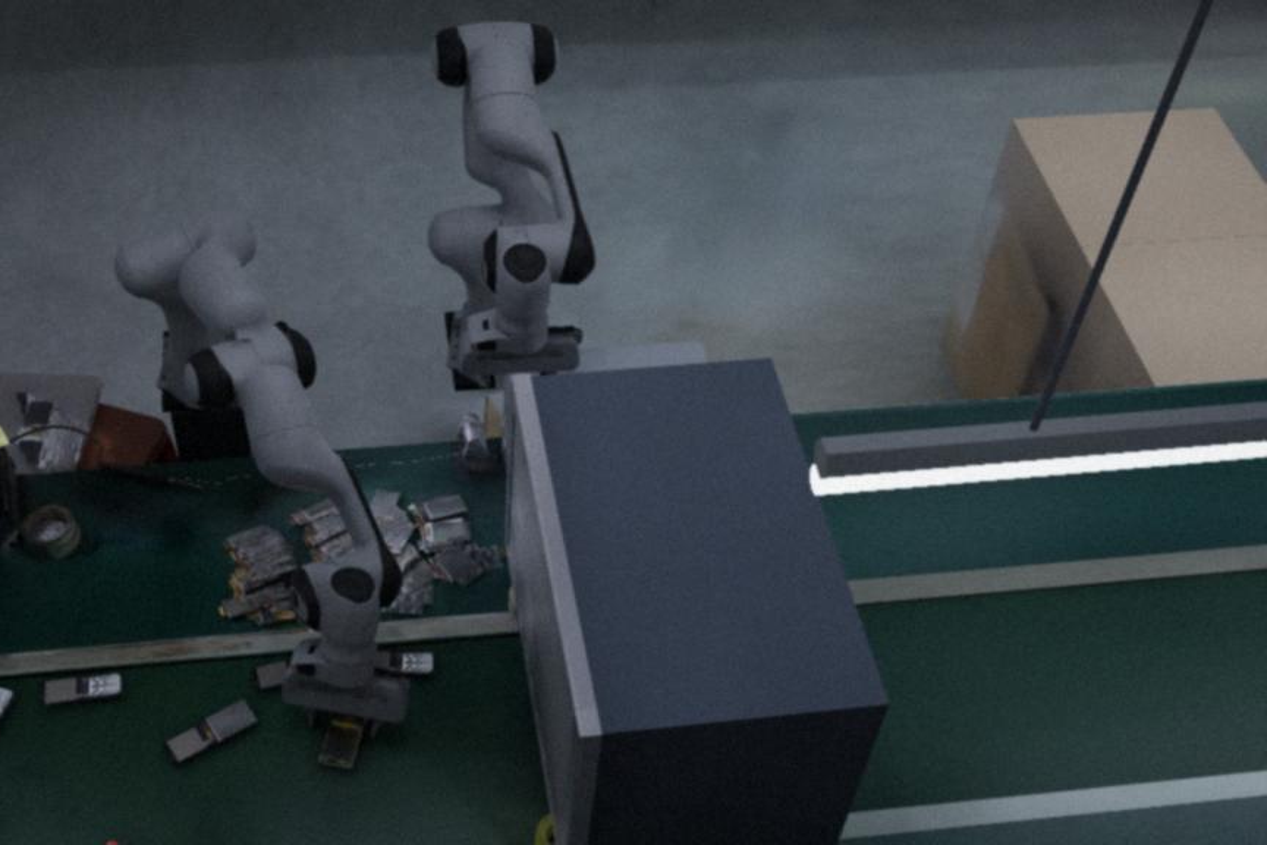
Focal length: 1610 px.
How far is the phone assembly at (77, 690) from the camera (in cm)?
258.4
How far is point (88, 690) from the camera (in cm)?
265.6
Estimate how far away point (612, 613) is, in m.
2.235
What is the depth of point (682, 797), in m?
2.262
